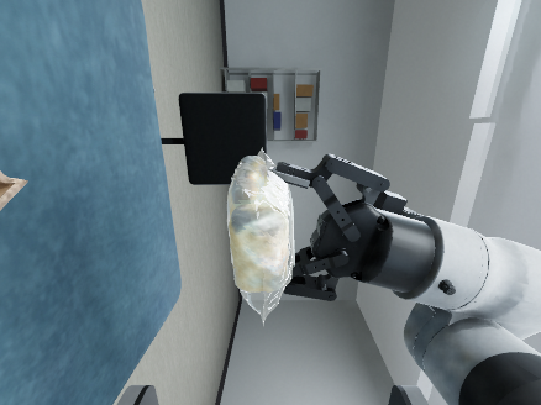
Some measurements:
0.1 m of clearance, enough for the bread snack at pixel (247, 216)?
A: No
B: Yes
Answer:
B
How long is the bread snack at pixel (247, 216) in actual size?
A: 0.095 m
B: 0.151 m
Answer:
B
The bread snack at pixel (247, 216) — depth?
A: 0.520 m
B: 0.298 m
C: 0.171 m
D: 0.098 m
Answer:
C
